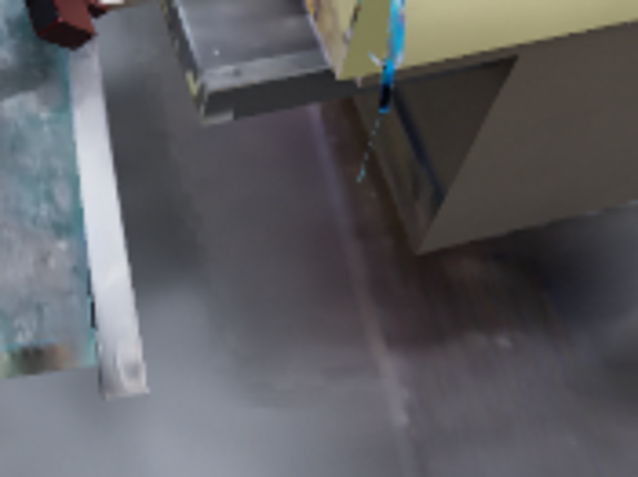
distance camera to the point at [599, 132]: 210 centimeters
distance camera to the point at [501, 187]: 219 centimeters
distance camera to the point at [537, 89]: 185 centimeters
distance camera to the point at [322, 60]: 162 centimeters
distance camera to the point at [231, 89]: 159 centimeters
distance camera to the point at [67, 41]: 148 centimeters
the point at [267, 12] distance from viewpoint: 166 centimeters
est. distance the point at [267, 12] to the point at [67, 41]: 33 centimeters
